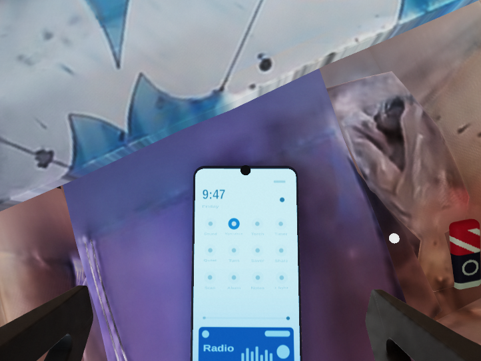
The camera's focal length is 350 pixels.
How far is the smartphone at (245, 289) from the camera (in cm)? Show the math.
Physical span: about 7.1 cm
Opposite edges: (191, 289), (300, 289)
Span in pixels = 300 - 191 = 109 px
Distance from the camera = focal length * physical span / span in pixels = 350 * 7.1 / 109 = 22.8 cm
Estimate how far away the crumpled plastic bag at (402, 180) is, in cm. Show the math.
Physical span: about 6.4 cm
Opposite edges: (376, 194), (451, 155)
Span in pixels = sqrt((451 - 376)^2 + (194 - 155)^2) = 85 px
Distance from the camera = focal length * physical span / span in pixels = 350 * 6.4 / 85 = 26.4 cm
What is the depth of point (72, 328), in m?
0.100
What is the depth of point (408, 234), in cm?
30.7
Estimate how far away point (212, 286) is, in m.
0.227
